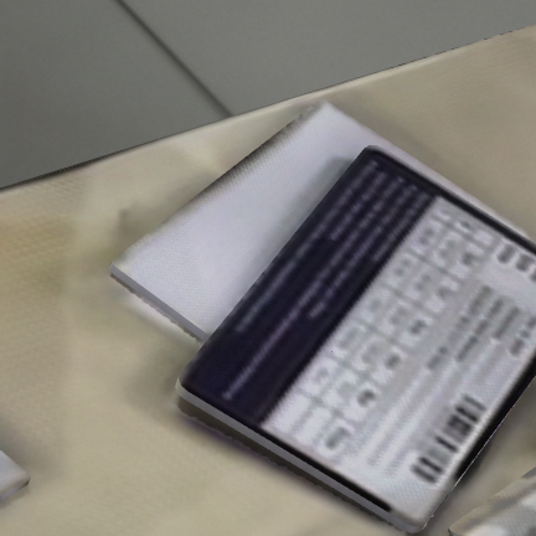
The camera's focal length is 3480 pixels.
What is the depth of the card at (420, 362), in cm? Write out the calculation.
Real size ~ 5.4 cm
Edges: (275, 256), (501, 422)
Size in pixels = sqrt((501 - 275)**2 + (422 - 256)**2) = 280 px
Distance from the camera = focal length * real size / size in pixels = 3480 * 5.4 / 280 = 67.1 cm
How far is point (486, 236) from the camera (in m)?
0.688
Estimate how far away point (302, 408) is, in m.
0.636
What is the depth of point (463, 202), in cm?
69.2
